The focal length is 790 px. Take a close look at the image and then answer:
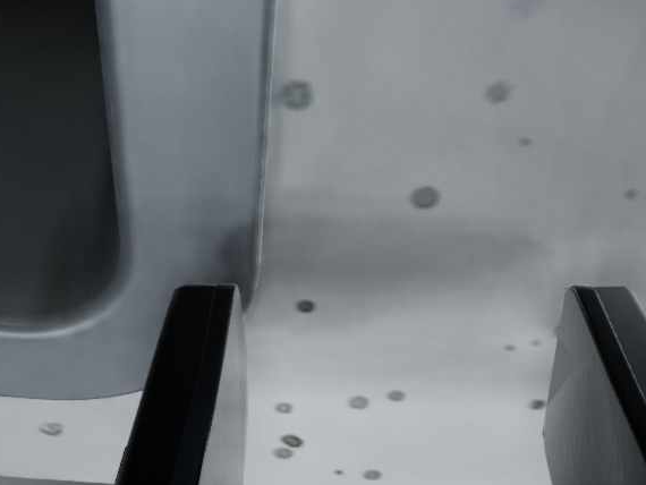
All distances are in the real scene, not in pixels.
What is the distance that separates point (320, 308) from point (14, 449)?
0.055m

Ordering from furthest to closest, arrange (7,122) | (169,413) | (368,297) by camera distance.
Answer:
(7,122)
(368,297)
(169,413)

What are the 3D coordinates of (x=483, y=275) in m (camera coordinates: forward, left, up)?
(0.090, -0.018, -0.004)

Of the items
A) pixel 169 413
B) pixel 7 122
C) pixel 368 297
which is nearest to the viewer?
pixel 169 413

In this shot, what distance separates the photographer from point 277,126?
7.7cm

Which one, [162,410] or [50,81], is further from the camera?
[50,81]

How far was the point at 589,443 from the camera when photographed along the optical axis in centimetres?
7.1

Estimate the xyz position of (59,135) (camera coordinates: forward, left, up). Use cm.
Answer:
(11.5, 3.8, 1.5)

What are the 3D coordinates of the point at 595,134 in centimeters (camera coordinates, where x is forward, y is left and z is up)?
(7.6, -2.6, 1.0)

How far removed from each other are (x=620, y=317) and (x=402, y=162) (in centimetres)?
2.5

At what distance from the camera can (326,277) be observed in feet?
0.297

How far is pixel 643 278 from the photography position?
89 mm

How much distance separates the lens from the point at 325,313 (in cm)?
9.5

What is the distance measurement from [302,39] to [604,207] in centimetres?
3.6

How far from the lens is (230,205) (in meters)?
0.080

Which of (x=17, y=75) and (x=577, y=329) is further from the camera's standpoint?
(x=17, y=75)

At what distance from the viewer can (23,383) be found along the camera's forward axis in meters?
0.101

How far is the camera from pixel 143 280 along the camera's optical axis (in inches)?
3.44

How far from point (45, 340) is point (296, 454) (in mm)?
41

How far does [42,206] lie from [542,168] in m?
0.065

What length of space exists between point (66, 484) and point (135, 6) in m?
1.283

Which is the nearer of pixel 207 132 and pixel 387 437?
pixel 207 132

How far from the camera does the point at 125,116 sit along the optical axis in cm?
7.3
